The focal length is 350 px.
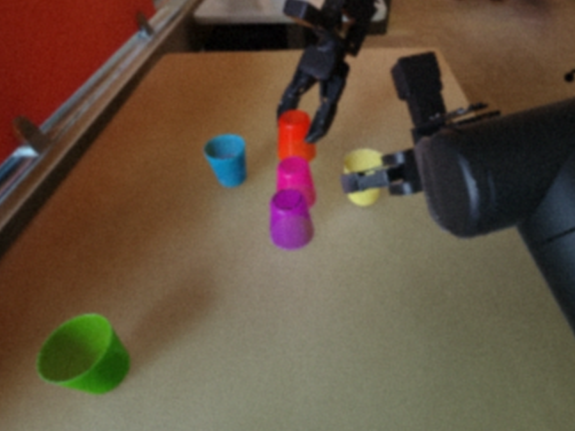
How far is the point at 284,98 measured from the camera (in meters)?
0.646

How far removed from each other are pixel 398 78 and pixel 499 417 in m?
0.410

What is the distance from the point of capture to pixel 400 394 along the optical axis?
0.428m

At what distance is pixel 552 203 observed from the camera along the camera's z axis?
184mm

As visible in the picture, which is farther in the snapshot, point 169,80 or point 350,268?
point 169,80

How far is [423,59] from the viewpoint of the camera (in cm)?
34.9

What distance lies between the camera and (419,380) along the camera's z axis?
435 mm

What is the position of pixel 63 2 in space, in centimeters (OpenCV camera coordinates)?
(-50.8, -50.2, 83.1)

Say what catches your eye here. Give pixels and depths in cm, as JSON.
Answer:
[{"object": "blue plastic cup", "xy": [233, 169], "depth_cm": 66.4}, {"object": "purple plastic cup", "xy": [286, 208], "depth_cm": 53.8}, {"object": "green plastic cup", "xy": [73, 355], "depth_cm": 47.8}, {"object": "orange plastic cup", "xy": [299, 126], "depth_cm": 60.9}]

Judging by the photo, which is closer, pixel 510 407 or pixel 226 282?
pixel 510 407

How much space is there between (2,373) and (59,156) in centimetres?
44.2

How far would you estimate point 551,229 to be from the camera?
185 mm

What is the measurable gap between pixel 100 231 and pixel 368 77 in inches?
30.84

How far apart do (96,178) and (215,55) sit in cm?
61.5

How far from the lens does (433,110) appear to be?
34.9 cm

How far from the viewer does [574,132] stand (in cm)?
18.2

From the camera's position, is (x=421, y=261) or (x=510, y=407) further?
(x=421, y=261)

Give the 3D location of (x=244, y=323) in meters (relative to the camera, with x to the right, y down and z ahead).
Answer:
(-0.054, 0.151, 0.516)
